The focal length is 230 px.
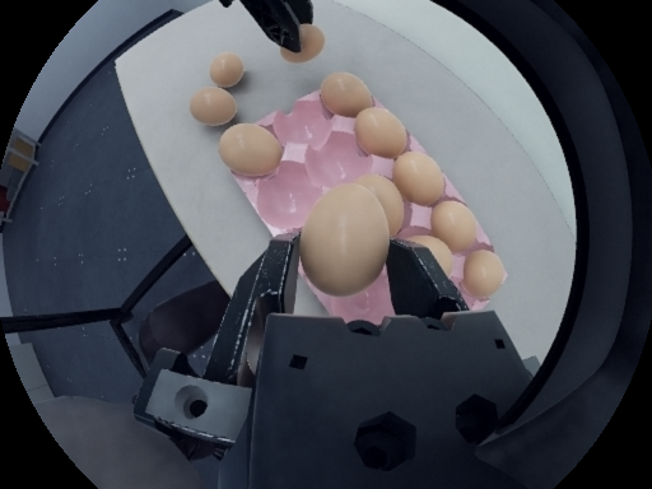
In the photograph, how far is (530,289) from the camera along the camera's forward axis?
189 millimetres

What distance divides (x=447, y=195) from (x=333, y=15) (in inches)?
13.39

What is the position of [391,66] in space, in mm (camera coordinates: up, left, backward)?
(222, -82, -220)

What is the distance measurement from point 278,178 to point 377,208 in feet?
0.360

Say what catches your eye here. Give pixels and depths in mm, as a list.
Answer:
- brown egg [413, 177]: 146 mm

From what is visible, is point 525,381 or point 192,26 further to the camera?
point 192,26

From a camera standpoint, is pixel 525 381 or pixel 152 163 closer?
pixel 525 381

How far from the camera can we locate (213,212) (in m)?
0.184

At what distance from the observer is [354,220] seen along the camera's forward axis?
8.4cm

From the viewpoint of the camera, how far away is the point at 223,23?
0.744 ft

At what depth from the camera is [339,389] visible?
0.019 m

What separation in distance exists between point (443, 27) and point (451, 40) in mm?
52

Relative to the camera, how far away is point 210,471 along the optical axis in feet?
2.536

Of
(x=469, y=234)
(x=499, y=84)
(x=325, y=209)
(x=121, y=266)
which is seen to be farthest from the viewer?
(x=121, y=266)

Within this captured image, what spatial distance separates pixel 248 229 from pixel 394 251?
13.0 cm

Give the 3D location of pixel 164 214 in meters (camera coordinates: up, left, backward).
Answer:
(0.154, 0.830, -0.978)

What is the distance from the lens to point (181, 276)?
3.092 feet

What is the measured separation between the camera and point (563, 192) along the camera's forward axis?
21.6 cm
